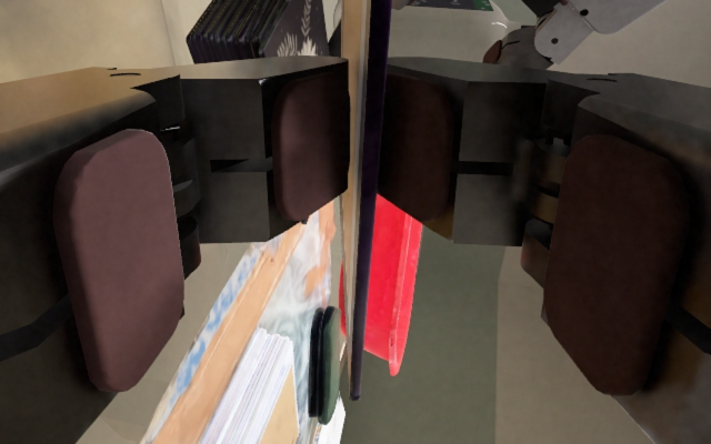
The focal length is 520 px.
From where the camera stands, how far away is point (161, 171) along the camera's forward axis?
0.07 m

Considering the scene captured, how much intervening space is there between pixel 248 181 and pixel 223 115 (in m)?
0.01

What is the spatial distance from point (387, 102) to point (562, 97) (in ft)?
0.14

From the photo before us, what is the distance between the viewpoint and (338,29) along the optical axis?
0.42 meters

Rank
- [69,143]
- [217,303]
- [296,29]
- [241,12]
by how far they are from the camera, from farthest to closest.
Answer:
1. [217,303]
2. [296,29]
3. [241,12]
4. [69,143]

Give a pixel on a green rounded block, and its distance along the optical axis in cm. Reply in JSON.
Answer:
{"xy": [330, 347], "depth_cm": 74.8}

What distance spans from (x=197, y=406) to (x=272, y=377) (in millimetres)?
91

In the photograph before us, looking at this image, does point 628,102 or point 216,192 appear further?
point 216,192

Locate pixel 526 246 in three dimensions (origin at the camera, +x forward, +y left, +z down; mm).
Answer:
(100, -33, 5)

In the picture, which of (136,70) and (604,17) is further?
(604,17)

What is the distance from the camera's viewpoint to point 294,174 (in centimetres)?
10.8

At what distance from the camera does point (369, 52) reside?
96 mm

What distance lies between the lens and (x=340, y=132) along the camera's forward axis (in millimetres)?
123

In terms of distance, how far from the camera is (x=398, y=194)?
121 mm

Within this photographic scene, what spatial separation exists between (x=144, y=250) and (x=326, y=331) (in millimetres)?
683

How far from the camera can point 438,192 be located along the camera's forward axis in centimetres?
10.6

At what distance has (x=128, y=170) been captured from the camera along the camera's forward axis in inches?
2.36

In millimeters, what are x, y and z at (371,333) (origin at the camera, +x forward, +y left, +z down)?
(896, -28, 191)
